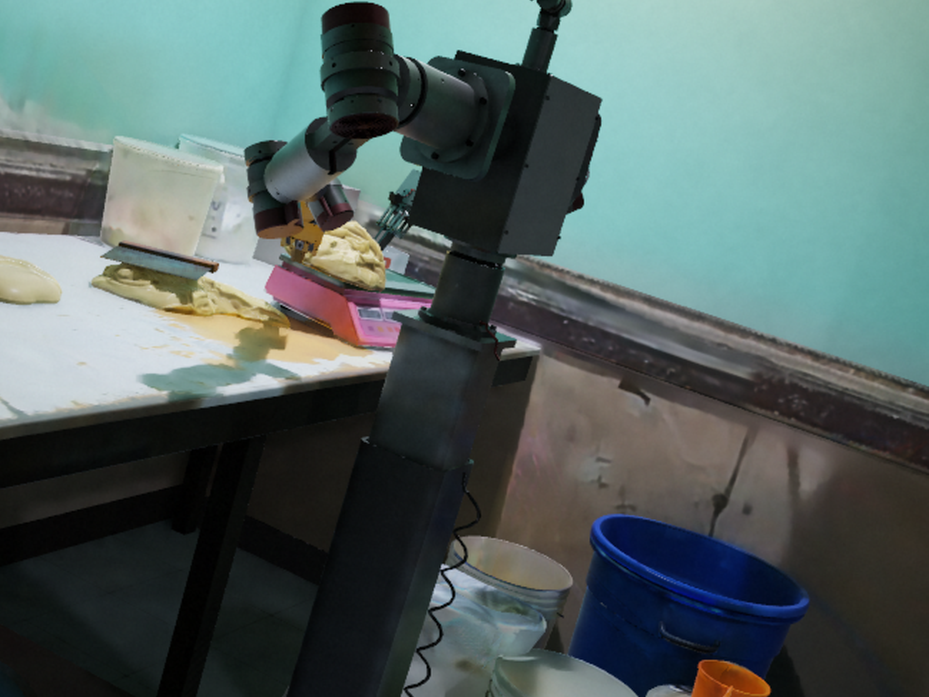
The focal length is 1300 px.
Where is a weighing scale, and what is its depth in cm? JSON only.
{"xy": [342, 311], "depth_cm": 264.9}
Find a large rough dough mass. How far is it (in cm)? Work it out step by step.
Pixel: (128, 288)
Edge pixels: (91, 279), (273, 306)
Apparent span = √((273 − 91)² + (306 − 279)²) = 184 px
Actual span ≈ 37.3 cm
Depth = focal length × actual span ÷ apparent span = 1300 × 37.3 ÷ 184 = 263.5 cm
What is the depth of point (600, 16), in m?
3.204
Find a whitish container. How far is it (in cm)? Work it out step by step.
Pixel: (162, 192)
Edge pixels: (107, 192), (204, 219)
Apparent span = √((204 − 107)² + (219 − 192)²) = 101 px
Actual span ≈ 22.7 cm
Depth = focal length × actual span ÷ apparent span = 1300 × 22.7 ÷ 101 = 292.2 cm
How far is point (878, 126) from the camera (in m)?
2.934
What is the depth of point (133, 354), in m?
2.057
